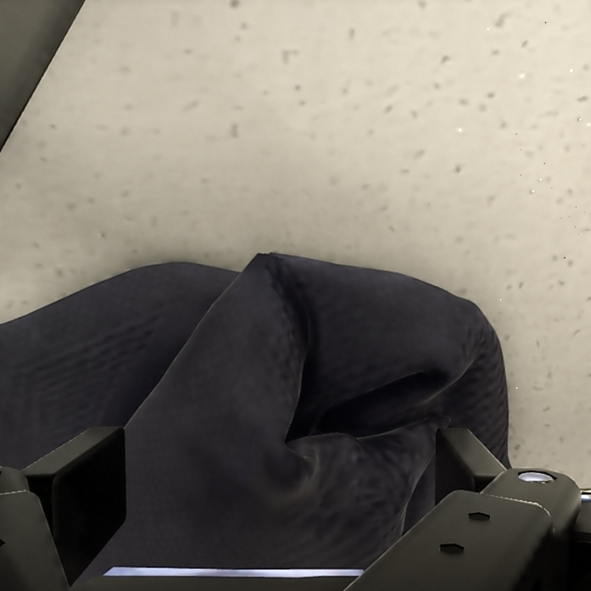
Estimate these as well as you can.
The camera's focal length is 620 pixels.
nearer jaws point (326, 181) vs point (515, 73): Point (326, 181)
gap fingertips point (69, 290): 12.5 cm
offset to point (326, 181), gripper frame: Right: 1.0 cm, then up: 7.7 cm, then forward: 7.3 cm
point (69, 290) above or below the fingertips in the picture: Above
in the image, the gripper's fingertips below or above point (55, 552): Above
